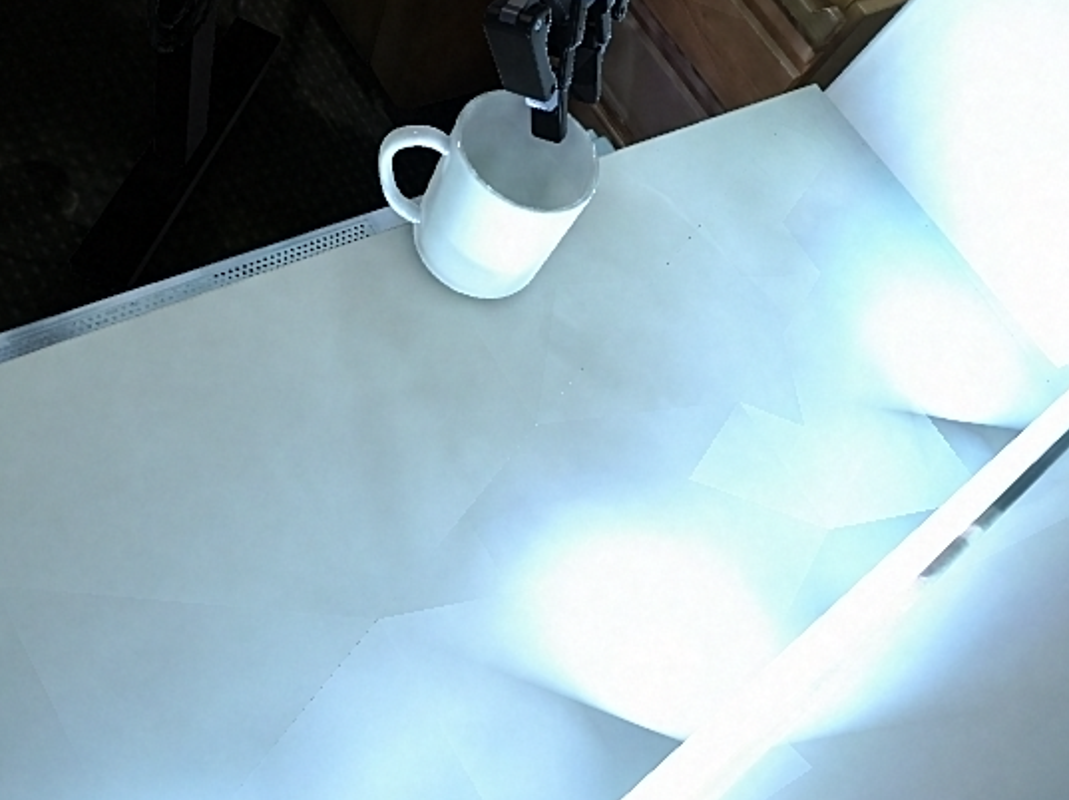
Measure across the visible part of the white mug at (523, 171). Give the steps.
Actual span ≈ 12.7 cm
Edge pixels: (414, 235), (587, 134)
Apparent span = sqrt((587 - 414)^2 + (235 - 134)^2) = 200 px
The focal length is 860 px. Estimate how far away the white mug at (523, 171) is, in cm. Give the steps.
Depth = focal length * actual span / apparent span = 860 * 12.7 / 200 = 54.6 cm
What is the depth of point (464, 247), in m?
0.532
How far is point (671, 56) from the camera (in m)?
1.190
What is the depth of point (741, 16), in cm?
108.0
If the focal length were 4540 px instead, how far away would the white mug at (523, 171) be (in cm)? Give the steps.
Depth = focal length * actual span / apparent span = 4540 * 12.7 / 200 = 288.3 cm
